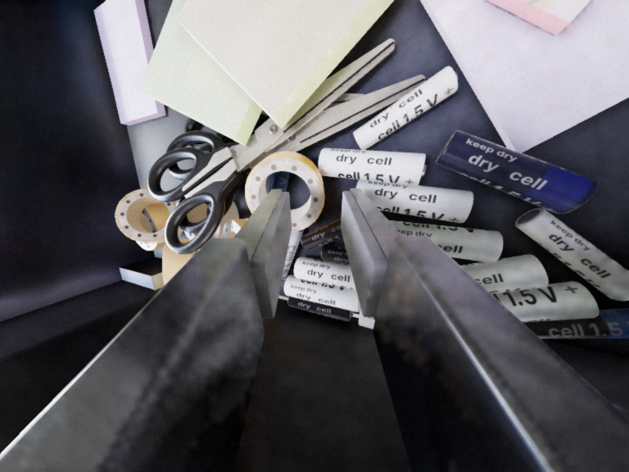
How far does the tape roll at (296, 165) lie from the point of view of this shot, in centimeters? 9.5 centimeters.
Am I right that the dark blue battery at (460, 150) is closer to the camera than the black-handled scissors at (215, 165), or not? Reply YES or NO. YES.
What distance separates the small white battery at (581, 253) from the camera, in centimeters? 7.5 centimeters.
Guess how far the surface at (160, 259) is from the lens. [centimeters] 20.1 centimeters.
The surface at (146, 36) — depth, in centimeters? 14.0 centimeters.
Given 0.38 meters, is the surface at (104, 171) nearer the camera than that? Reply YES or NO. YES.
